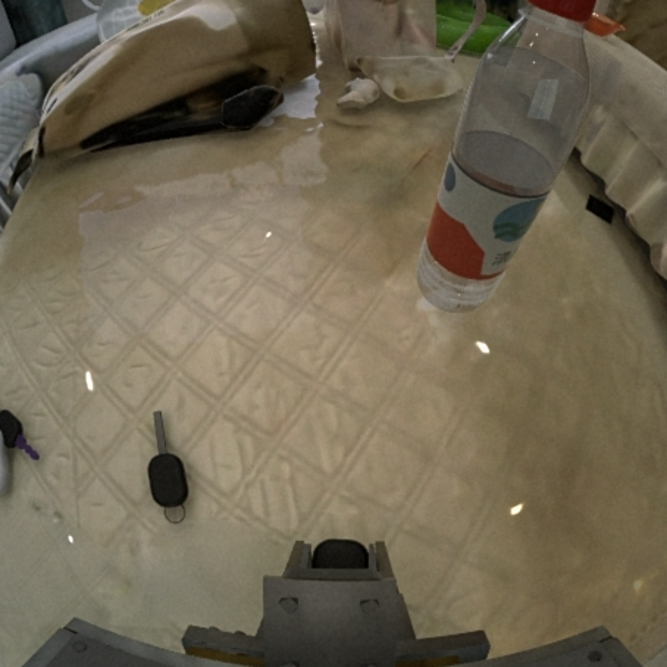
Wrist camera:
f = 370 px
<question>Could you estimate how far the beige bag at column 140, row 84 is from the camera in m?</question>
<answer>0.344 m</answer>
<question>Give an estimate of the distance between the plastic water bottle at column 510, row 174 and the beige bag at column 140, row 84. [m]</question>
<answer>0.440 m</answer>
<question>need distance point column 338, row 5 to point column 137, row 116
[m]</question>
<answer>0.318 m</answer>
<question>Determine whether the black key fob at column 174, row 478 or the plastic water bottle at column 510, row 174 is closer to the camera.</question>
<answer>the plastic water bottle</answer>
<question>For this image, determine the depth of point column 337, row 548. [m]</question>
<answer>0.153 m</answer>
